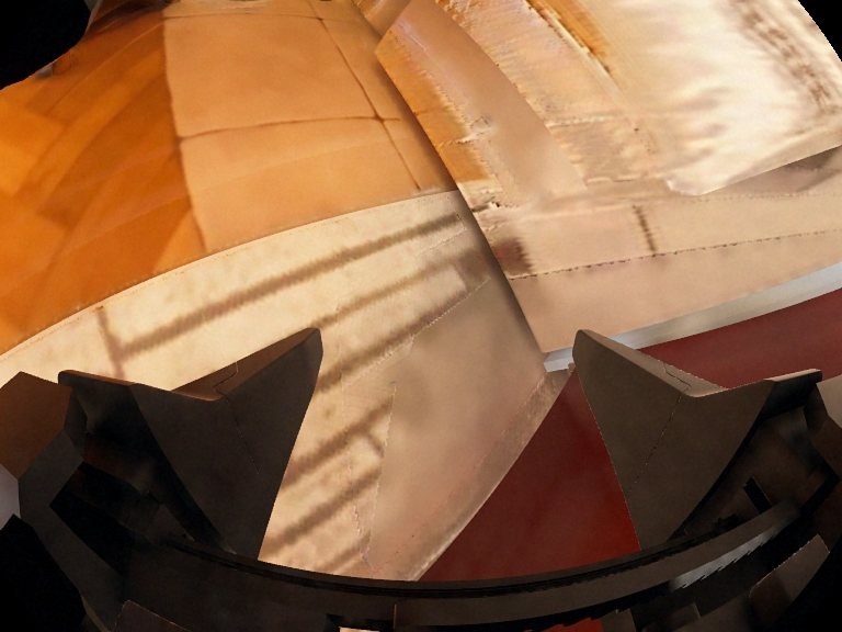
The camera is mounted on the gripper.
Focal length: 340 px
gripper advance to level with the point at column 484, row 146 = 35.0 centimeters
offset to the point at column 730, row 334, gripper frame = right: 31.8 centimeters, then down: 7.0 centimeters, then forward: 13.2 centimeters
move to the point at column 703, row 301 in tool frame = right: 28.5 centimeters, then down: 4.5 centimeters, then forward: 16.1 centimeters
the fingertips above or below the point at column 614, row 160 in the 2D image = below
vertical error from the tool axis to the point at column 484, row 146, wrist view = up: 8.6 centimeters
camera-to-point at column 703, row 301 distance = 27.0 centimeters
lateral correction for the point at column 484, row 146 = right: 6.4 centimeters
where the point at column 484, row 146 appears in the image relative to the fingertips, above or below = above
